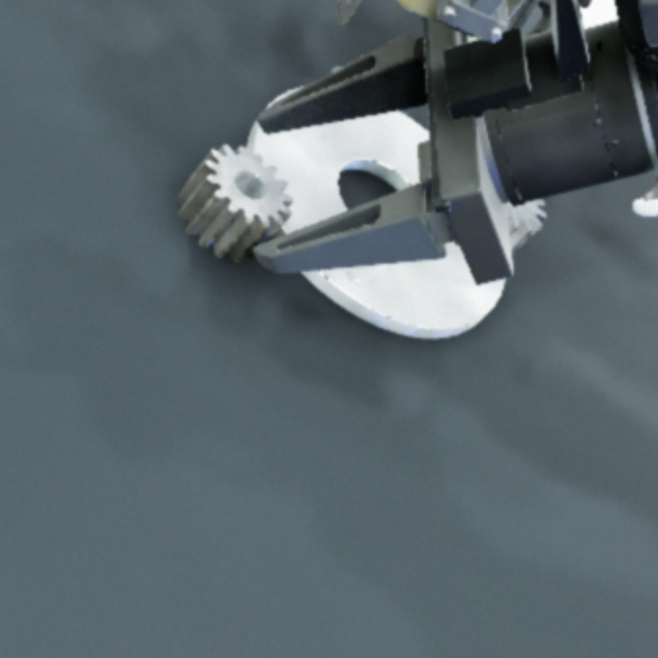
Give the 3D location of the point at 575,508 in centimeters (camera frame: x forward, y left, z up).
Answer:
(71.2, -10.6, -7.8)

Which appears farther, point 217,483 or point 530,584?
point 530,584

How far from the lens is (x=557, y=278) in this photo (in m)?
0.80

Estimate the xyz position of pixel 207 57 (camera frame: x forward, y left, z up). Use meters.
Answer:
(0.749, 0.055, 0.123)

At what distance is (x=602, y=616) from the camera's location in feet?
2.24

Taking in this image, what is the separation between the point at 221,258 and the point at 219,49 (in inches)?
5.03

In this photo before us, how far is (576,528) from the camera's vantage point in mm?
705

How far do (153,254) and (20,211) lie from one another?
2.27 inches

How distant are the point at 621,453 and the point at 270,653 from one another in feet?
0.80

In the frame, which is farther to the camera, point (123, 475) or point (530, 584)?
point (530, 584)

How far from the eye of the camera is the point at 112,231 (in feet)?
2.13

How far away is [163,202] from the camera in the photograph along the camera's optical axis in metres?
0.68

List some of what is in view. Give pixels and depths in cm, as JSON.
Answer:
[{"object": "silver gear", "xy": [239, 219], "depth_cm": 66.5}]

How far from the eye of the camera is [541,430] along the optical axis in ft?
2.39

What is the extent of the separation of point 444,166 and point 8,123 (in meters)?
0.18

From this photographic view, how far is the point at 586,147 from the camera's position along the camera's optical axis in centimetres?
59.8

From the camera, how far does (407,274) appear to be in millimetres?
726
